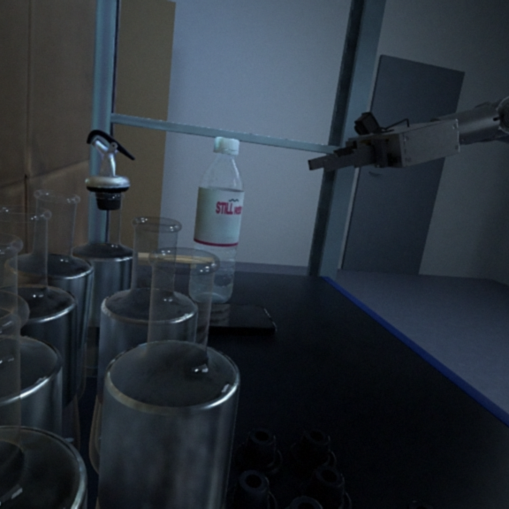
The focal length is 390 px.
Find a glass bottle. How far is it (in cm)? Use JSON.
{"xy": [185, 412], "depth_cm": 14.1}
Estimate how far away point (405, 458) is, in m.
0.283
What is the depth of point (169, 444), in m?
0.142
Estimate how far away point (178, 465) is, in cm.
14.5
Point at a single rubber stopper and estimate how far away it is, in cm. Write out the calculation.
Position in the image: (320, 452)
Endpoints: (289, 460), (329, 446)
Size in the image = sqrt((329 - 289)**2 + (460 - 446)**2) = 42 px
Actual size ~ 2.9 cm
Distance from the camera = focal length * actual size / size in the image = 390 * 2.9 / 42 = 26.9 cm
